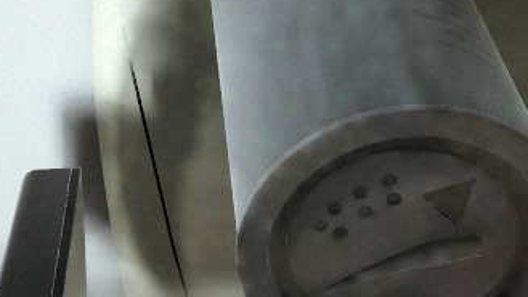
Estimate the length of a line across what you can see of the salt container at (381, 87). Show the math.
Real size ≈ 3.9 cm
Edge pixels: (220, 86), (502, 58)
Size in pixels = √((502 - 220)² + (86 - 58)²) = 283 px
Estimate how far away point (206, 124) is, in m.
0.25
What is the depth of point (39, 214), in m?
0.14
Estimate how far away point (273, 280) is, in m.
0.16
